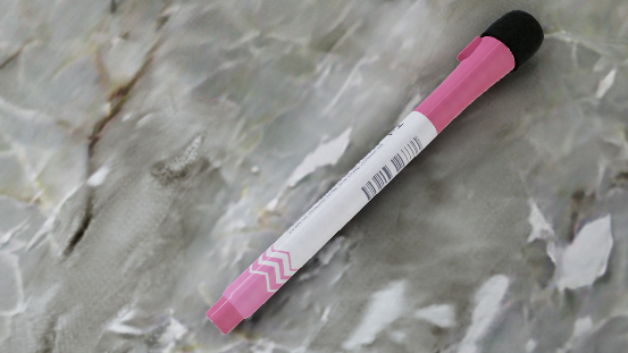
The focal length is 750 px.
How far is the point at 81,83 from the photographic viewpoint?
0.255 metres

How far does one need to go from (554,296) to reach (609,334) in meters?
0.018

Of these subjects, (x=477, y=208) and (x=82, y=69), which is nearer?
(x=477, y=208)

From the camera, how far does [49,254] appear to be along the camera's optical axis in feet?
0.760

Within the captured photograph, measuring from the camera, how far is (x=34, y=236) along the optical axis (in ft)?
0.768

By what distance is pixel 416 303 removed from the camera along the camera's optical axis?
0.734ft

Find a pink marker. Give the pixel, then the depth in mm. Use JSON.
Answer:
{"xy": [268, 269], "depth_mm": 217}

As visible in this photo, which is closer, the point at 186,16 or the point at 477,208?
the point at 477,208

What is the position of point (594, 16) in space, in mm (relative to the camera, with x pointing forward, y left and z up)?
(260, -96, 55)

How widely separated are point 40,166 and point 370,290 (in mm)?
114

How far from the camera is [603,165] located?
0.786 ft

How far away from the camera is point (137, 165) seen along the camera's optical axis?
243 mm

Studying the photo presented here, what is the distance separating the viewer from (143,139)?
0.246m

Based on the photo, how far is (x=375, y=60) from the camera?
0.839 ft

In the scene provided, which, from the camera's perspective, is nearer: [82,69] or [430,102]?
[430,102]

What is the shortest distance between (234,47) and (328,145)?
0.050m

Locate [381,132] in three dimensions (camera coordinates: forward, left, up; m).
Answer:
(0.245, -0.022, 0.014)

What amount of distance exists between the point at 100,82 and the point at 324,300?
0.107 meters
